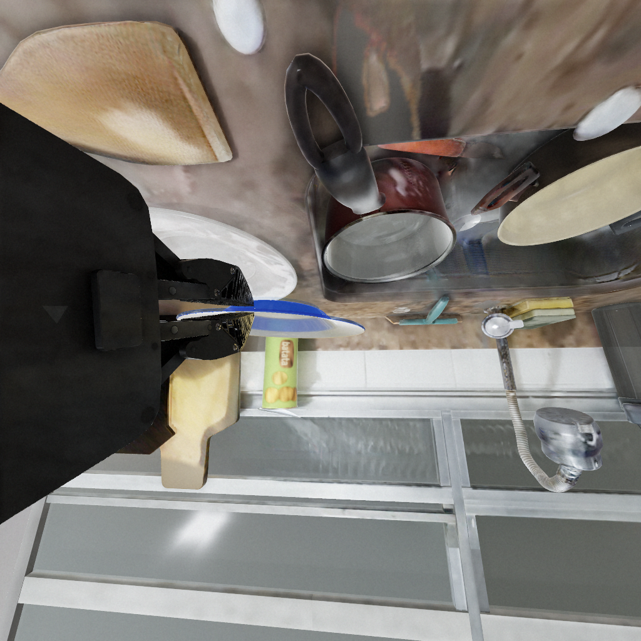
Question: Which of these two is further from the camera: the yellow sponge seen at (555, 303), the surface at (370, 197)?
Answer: yellow sponge seen at (555, 303)

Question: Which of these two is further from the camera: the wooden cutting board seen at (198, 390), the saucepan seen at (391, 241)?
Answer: wooden cutting board

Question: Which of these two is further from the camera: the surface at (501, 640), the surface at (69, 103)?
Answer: surface at (501, 640)

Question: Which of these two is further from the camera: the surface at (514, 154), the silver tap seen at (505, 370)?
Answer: silver tap seen at (505, 370)

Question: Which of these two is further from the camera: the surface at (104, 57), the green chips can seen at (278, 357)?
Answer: green chips can seen at (278, 357)

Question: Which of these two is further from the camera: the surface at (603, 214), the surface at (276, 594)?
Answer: surface at (276, 594)

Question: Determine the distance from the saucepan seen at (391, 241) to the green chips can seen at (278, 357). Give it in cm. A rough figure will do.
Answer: 33

